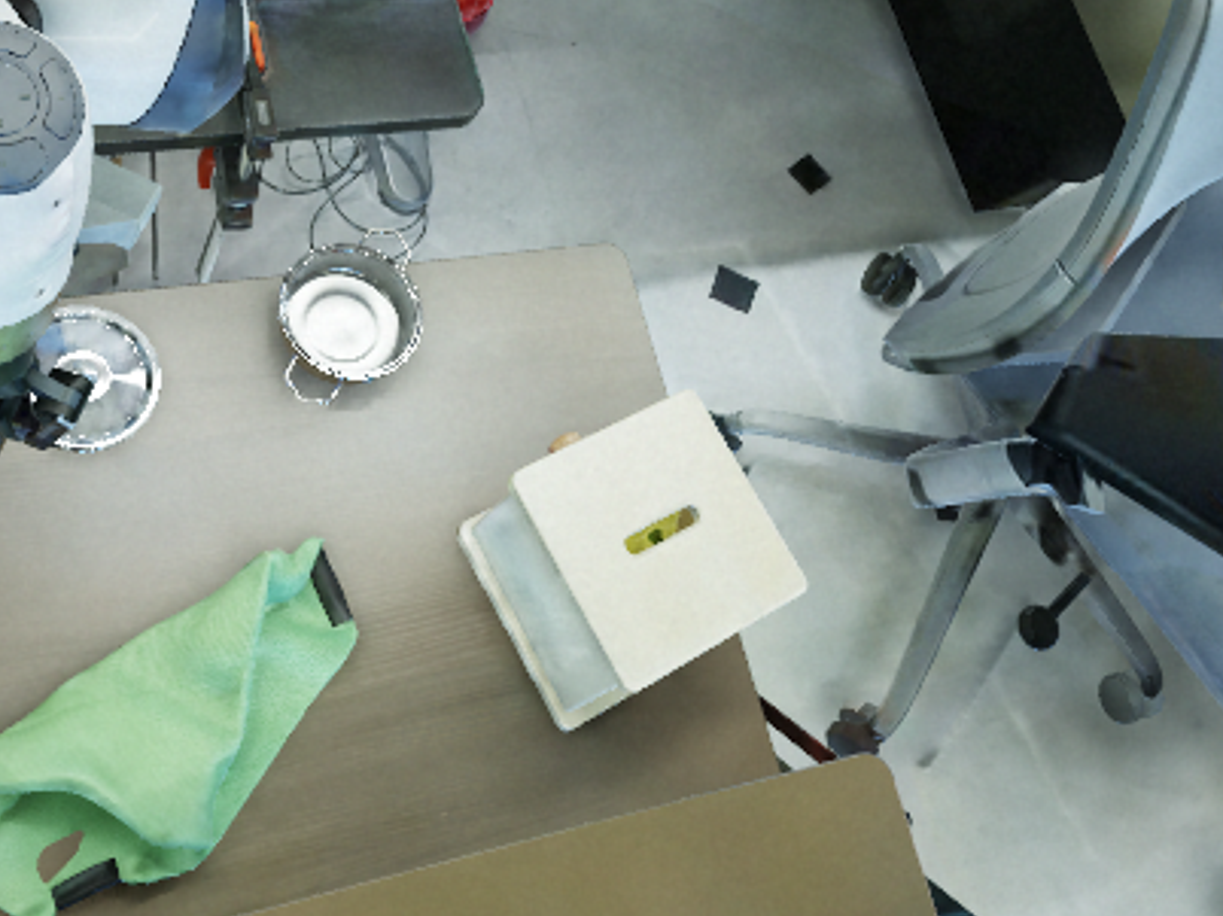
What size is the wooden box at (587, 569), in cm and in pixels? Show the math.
Physical size ≈ 18.4 cm
Edges: (502, 620), (745, 477)
Size in pixels = √((745 - 502)² + (620 - 477)²) = 282 px
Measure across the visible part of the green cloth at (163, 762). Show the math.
Physical size ≈ 12.5 cm
Edges: (98, 664), (217, 842)
Size in pixels = √((217 - 98)² + (842 - 664)²) = 214 px
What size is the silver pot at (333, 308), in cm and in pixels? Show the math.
Physical size ≈ 9.8 cm
Edges: (322, 247), (369, 379)
Size in pixels = √((369 - 322)² + (379 - 247)²) = 140 px
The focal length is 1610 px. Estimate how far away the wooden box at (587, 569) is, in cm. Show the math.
Distance = focal length × physical size / size in pixels = 1610 × 18.4 / 282 = 105.0 cm
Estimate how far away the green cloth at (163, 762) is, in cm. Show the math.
Distance = focal length × physical size / size in pixels = 1610 × 12.5 / 214 = 94.0 cm
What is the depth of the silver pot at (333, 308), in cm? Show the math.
Distance = focal length × physical size / size in pixels = 1610 × 9.8 / 140 = 112.7 cm
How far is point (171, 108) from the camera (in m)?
0.748
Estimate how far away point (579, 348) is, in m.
1.167
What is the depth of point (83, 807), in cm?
92.6
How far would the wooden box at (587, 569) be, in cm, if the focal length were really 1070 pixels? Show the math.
Distance = focal length × physical size / size in pixels = 1070 × 18.4 / 282 = 69.8 cm
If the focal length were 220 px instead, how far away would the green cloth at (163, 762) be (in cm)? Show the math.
Distance = focal length × physical size / size in pixels = 220 × 12.5 / 214 = 12.9 cm
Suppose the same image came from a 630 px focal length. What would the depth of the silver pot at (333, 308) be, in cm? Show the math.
Distance = focal length × physical size / size in pixels = 630 × 9.8 / 140 = 44.1 cm
